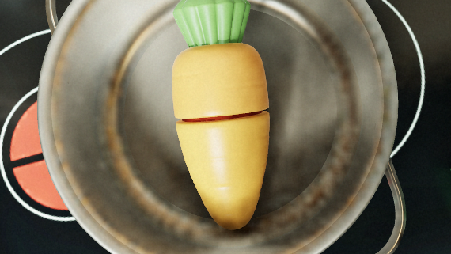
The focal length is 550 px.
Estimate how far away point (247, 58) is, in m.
0.204
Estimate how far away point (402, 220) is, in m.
0.189
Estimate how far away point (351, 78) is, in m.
0.233
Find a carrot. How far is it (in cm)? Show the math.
Position in the image: (231, 163)
Edge pixels: (190, 176), (265, 168)
Size in pixels = √((265 − 190)² + (176 − 168)²) = 75 px
True size ≈ 2.9 cm
Depth = focal length × true size ÷ size in pixels = 550 × 2.9 ÷ 75 = 21.3 cm
